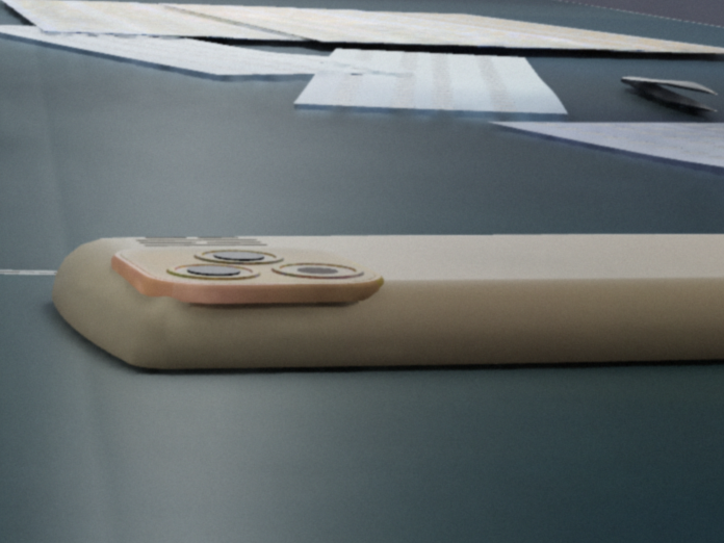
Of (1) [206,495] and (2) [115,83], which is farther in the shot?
(2) [115,83]

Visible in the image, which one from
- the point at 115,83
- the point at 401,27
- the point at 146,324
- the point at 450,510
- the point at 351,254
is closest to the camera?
the point at 450,510

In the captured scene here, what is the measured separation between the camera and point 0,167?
46.5 cm

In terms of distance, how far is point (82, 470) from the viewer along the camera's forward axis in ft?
0.703

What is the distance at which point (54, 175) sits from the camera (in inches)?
17.95

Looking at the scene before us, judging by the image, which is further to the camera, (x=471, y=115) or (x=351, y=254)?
(x=471, y=115)

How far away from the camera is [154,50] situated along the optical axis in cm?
87.1

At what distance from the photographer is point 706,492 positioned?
217 mm

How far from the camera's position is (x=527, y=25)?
122.4 centimetres

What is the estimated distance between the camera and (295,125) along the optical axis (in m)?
0.594

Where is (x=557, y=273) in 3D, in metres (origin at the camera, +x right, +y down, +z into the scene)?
(0.025, 0.000, 0.289)

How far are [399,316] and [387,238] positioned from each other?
0.044 m

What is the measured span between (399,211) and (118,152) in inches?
4.16

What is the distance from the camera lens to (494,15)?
1455 millimetres

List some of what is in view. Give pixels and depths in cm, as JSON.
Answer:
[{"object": "beige phone case", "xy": [138, 280], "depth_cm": 26.9}, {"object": "black tweezers", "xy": [677, 101], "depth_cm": 71.2}, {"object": "white dot sheet", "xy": [166, 46], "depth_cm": 90.5}]

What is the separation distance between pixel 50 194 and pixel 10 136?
4.31 inches

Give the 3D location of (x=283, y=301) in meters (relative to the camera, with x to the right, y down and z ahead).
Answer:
(-0.009, 0.004, 0.266)

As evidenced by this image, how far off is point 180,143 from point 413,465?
0.319 metres
